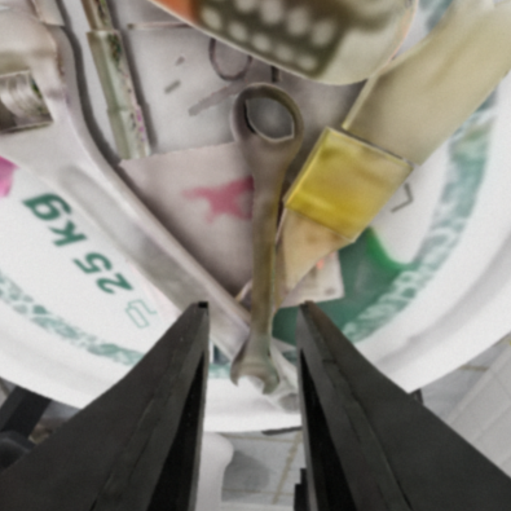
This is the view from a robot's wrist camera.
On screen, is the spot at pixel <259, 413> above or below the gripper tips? Below.
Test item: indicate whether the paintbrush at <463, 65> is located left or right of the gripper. right
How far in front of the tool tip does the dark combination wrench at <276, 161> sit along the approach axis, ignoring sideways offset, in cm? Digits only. 4.1
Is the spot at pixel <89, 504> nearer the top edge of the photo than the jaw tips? No.
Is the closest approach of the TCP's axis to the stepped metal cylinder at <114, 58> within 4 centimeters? No.
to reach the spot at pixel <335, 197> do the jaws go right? Yes.
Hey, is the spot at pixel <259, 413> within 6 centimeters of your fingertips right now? No.
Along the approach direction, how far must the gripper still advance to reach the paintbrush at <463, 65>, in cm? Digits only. 3.6
